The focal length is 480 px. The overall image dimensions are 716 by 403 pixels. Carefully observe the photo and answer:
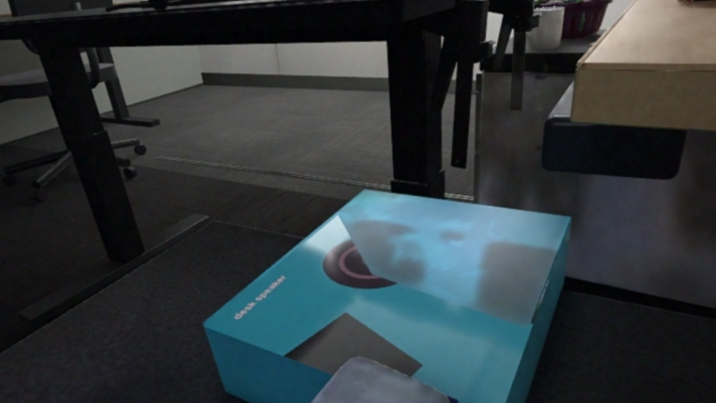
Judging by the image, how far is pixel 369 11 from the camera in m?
0.426

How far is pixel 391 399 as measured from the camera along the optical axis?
0.443 feet

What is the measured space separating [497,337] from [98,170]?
51.64 inches

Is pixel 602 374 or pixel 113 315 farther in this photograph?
pixel 113 315

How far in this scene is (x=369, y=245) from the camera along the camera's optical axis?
0.853ft

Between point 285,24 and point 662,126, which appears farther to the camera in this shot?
point 285,24

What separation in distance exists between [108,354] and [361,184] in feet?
5.494

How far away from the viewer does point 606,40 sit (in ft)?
0.898

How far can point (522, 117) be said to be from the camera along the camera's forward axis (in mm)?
1085

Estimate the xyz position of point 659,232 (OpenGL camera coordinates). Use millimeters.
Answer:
(645, -67, -1036)

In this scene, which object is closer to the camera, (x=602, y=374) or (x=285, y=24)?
(x=602, y=374)

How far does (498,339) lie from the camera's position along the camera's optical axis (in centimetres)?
18.7

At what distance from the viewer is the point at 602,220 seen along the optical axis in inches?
42.78

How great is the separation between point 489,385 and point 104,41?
43.30 inches

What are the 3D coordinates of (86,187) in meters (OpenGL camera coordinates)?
(-0.738, 0.037, -1.292)

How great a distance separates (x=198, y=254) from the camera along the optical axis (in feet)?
1.154

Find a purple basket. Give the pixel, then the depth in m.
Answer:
[591,6], 1.093 m

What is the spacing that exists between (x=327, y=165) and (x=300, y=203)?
39.4 cm
